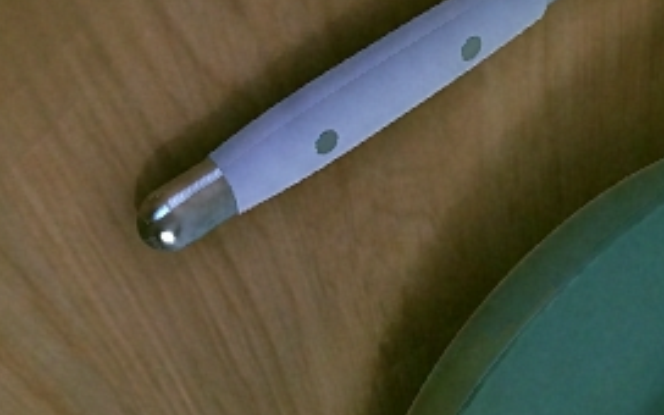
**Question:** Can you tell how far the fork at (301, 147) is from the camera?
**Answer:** approximately 6.7 in

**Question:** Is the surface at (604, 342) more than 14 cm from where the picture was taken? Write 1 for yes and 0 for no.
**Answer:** 1

